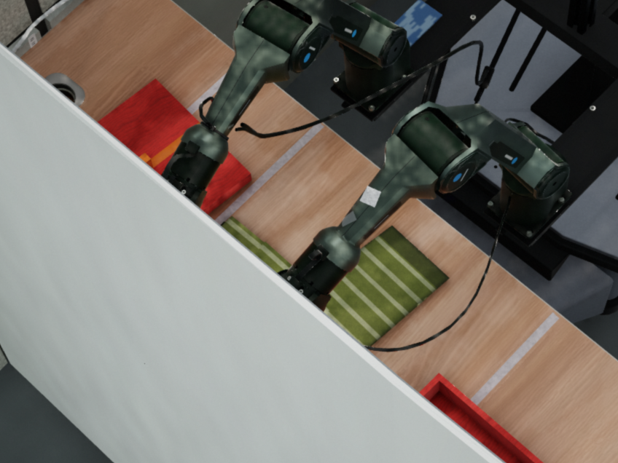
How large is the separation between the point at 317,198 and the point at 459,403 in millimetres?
375

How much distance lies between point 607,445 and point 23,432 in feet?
4.07

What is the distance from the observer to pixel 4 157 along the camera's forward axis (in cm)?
201.0

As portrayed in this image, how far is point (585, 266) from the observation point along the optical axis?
115.59 inches

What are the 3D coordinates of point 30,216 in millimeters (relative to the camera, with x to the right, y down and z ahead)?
(-339, -18, 2133)

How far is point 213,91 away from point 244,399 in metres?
0.73

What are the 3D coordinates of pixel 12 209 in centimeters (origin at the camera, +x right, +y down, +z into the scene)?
(-37.0, -2.8, 218.5)

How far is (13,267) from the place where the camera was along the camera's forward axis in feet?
8.11

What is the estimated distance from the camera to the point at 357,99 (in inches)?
100.07

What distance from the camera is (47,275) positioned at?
2.33 metres

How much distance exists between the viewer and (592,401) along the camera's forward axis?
2.32 m

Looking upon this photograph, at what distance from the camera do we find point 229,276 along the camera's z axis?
5.389 feet

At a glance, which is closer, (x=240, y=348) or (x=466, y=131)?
(x=240, y=348)

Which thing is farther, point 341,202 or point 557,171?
point 341,202

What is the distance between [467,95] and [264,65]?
0.96 m

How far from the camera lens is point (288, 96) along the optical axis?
2.56m

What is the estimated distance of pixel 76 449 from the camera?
122.69 inches

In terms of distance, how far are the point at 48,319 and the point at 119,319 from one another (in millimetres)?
414

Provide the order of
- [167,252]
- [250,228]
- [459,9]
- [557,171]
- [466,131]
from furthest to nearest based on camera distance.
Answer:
1. [459,9]
2. [250,228]
3. [557,171]
4. [466,131]
5. [167,252]

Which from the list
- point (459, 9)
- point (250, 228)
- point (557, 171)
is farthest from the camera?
point (459, 9)

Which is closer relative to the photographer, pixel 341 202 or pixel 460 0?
pixel 341 202

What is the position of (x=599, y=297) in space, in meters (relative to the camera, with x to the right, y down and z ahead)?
(0.489, 0.111, 2.949)

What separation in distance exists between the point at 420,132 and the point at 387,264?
384 millimetres
